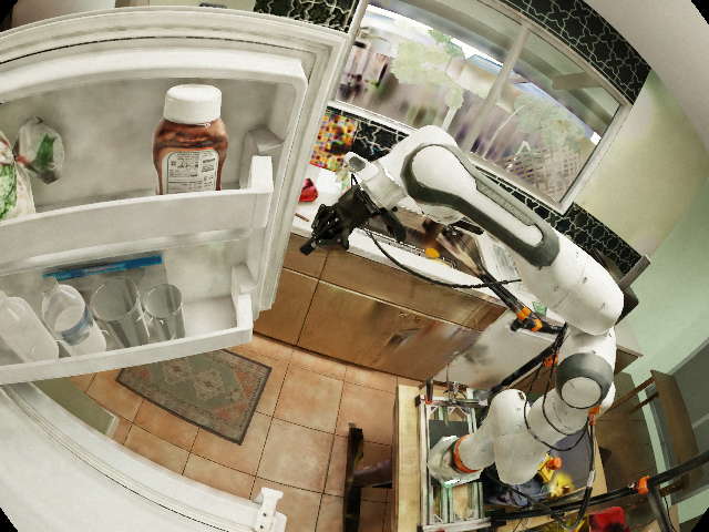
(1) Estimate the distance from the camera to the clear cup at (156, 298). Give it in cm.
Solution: 39.7 cm
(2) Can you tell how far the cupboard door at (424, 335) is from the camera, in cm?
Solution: 147.8 cm
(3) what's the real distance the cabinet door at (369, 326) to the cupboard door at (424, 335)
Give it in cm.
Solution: 29.4 cm
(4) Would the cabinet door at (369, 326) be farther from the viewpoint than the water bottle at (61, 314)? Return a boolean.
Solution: true
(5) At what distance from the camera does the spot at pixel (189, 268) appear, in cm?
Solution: 43.8 cm
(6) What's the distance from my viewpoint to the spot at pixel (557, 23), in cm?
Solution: 86.9 cm
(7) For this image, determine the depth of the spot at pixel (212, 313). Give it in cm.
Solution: 49.3 cm
